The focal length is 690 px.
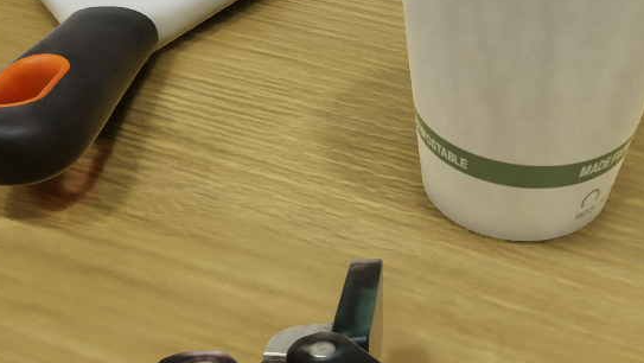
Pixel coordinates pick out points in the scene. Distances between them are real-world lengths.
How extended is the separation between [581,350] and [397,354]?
4.8 cm

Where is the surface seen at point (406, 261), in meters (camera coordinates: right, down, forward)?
(0.025, 0.023, 0.198)

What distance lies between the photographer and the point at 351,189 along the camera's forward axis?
0.740 feet

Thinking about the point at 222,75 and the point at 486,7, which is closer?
the point at 486,7

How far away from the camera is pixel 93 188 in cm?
23.6

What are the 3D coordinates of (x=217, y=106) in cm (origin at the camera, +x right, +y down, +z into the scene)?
(-3.8, -2.8, 26.9)

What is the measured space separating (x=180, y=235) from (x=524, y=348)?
0.107m

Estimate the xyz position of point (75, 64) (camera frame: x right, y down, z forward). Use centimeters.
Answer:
(-7.7, -3.7, 23.5)

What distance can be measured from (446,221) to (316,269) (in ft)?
0.143

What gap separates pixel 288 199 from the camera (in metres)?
0.224

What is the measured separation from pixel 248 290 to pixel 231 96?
101 millimetres

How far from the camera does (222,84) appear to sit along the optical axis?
280 mm

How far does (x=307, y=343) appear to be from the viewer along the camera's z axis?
0.115 metres

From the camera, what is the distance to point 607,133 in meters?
0.172

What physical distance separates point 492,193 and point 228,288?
79 mm

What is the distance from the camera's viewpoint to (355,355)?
0.362 feet

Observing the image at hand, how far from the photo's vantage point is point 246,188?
9.06 inches

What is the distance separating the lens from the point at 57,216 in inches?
8.91

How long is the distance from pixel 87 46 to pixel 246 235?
90mm
